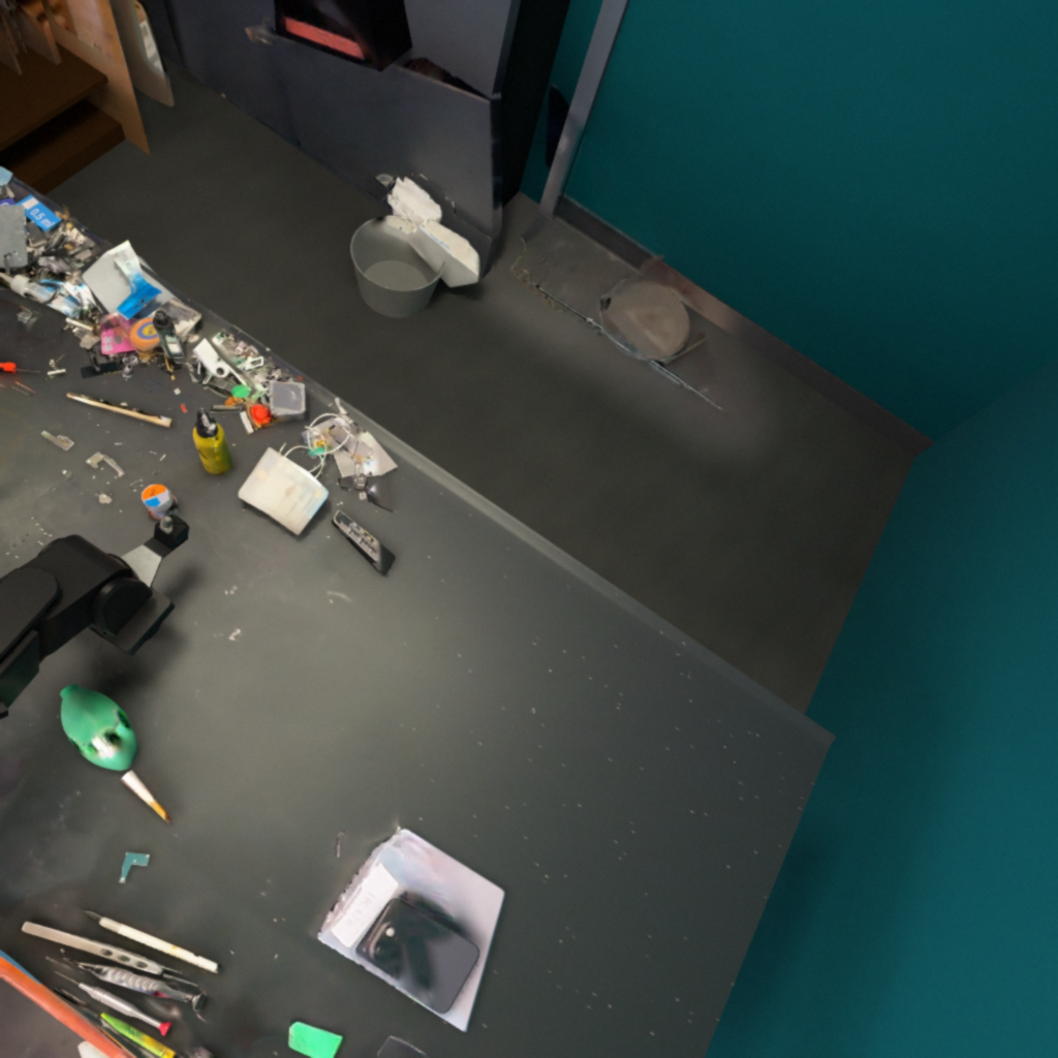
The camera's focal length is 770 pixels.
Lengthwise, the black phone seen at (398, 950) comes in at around 11.7 centimeters.
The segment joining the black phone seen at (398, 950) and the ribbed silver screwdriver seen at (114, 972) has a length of 27.3 centimeters.
